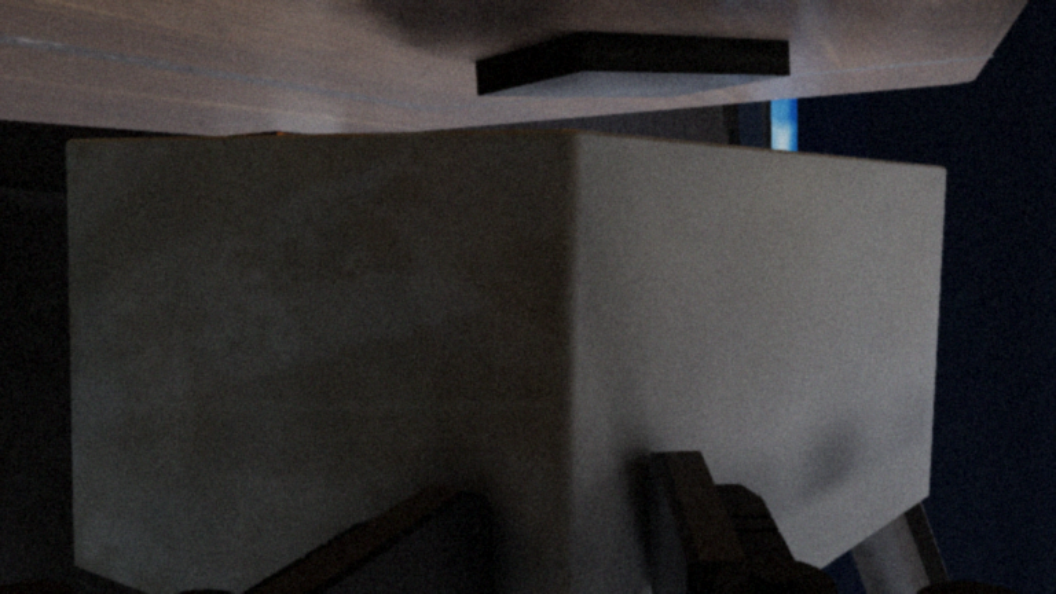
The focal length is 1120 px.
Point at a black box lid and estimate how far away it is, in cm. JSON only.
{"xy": [586, 58], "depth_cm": 60.8}
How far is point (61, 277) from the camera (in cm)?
92.8
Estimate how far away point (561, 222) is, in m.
0.137
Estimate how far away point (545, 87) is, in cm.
67.5
